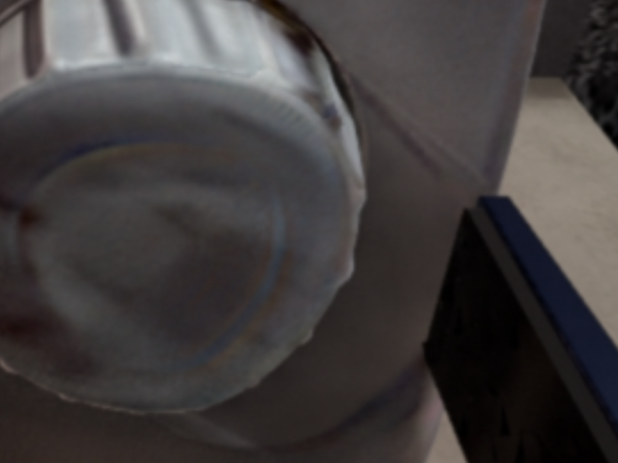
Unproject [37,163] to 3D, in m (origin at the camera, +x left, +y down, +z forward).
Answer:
(0.032, -0.008, 0.109)

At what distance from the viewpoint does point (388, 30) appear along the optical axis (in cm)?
13.1

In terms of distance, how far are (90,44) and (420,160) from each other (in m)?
0.054

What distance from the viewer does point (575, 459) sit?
9.4cm

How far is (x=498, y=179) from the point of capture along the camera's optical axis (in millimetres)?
146

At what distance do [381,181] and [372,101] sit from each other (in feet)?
0.041

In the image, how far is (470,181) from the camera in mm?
145

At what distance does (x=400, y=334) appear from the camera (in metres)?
0.155

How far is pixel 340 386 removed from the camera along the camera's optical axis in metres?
0.159

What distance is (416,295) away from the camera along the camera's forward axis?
0.152 m

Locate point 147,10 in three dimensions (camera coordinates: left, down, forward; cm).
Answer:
(2.0, -2.7, 11.2)

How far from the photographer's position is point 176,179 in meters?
0.116

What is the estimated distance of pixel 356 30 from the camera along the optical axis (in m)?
0.130

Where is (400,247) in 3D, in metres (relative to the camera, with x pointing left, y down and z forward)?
(-0.013, 0.002, 0.148)
